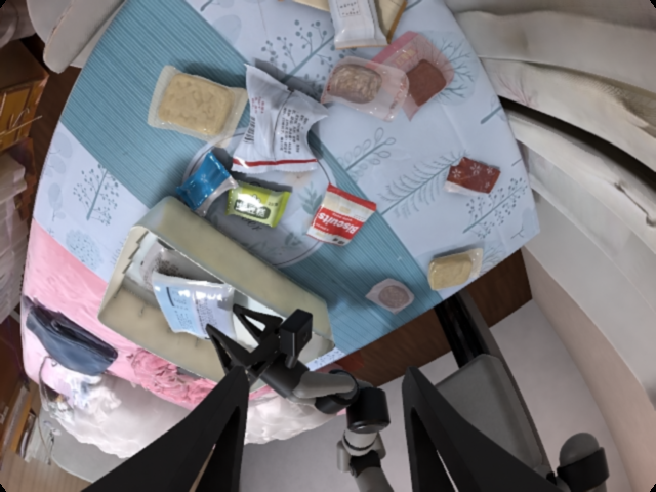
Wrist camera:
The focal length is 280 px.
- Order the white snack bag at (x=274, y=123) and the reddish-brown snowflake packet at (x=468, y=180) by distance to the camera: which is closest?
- In the depth comparison of the white snack bag at (x=274, y=123) and the reddish-brown snowflake packet at (x=468, y=180), the closer one is the white snack bag.
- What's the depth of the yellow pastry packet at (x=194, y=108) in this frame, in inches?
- The depth of the yellow pastry packet at (x=194, y=108) is 9.6 inches.
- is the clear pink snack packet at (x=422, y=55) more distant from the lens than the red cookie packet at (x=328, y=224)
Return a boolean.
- false
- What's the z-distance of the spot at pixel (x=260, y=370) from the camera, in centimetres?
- Relative to the camera, the spot at pixel (x=260, y=370) sits at a depth of 31.1 centimetres.
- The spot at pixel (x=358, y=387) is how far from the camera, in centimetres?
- The distance from the camera to the spot at pixel (x=358, y=387) is 36.6 centimetres.
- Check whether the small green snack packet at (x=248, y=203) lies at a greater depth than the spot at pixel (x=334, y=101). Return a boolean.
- true
